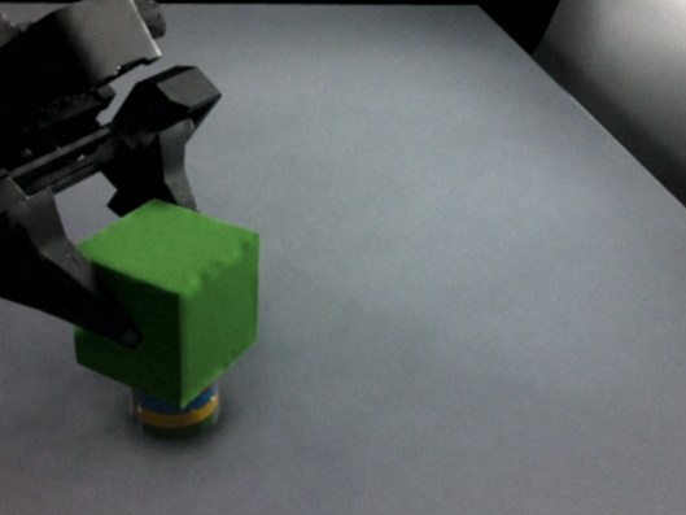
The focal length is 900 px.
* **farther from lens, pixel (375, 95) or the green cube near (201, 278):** Pixel (375, 95).
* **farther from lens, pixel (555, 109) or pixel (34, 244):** Pixel (555, 109).
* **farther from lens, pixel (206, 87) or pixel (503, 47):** Pixel (503, 47).
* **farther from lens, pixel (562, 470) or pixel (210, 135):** Pixel (210, 135).
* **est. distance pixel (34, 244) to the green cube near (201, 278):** 3 inches.
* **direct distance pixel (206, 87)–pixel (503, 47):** 24 inches.
